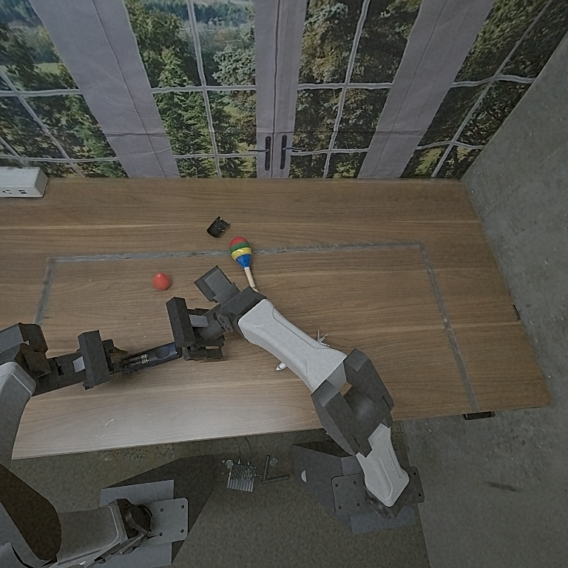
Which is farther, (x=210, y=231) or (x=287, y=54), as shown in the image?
(x=210, y=231)

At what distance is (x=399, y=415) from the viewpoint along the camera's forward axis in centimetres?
76.9

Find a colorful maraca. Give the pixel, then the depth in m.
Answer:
(239, 246), 0.849 m

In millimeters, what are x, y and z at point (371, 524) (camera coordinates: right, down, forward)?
(183, 503, 673)

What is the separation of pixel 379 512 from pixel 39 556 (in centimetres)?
52.9

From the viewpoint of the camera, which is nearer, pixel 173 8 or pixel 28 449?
pixel 173 8

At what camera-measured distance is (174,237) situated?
90.5cm

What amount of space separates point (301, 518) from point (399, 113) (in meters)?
1.58

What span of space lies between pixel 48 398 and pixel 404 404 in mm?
811

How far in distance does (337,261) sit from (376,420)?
21.62 inches

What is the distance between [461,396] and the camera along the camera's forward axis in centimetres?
80.4

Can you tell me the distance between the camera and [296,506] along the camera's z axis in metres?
1.41

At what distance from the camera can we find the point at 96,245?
34.22 inches

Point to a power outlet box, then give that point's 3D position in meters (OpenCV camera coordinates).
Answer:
(20, 180), at (-0.714, -0.282, 0.874)

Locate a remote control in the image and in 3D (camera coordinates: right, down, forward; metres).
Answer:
[157,357], at (-0.291, 0.170, 0.745)

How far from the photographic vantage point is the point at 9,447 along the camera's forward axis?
14.62 inches

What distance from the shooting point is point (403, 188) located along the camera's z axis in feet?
3.52

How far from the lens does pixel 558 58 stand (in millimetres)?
797

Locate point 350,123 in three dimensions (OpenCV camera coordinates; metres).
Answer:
(0.183, -0.438, 0.881)

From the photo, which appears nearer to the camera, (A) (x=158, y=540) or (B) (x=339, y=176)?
(A) (x=158, y=540)
